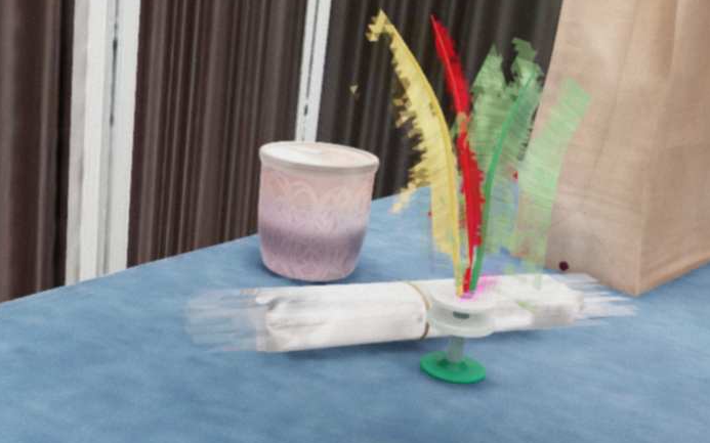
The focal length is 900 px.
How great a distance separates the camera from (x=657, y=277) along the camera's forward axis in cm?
70.9

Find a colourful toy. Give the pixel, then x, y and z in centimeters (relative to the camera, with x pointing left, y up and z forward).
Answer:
(517, 118), at (-8.8, 5.6, 49.6)

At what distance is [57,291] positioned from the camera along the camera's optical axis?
1.842ft

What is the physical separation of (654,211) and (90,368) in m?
0.43

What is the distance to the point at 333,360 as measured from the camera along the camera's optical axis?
20.07 inches

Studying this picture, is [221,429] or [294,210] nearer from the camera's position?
[221,429]

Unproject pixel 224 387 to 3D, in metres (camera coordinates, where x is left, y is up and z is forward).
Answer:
(0.068, -0.086, 0.461)

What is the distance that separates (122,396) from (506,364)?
8.88 inches

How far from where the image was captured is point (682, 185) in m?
0.71

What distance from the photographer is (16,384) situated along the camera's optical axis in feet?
1.43

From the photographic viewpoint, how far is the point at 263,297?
508mm

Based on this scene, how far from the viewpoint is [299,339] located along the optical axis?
1.621 feet

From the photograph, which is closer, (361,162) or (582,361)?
(582,361)

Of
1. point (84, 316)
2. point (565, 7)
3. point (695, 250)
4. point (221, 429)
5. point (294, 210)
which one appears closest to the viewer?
point (221, 429)

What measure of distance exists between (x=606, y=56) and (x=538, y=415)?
326mm

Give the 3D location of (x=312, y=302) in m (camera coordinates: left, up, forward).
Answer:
(0.024, -0.046, 0.505)

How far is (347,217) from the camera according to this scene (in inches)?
24.40

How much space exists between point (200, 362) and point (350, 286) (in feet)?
0.33
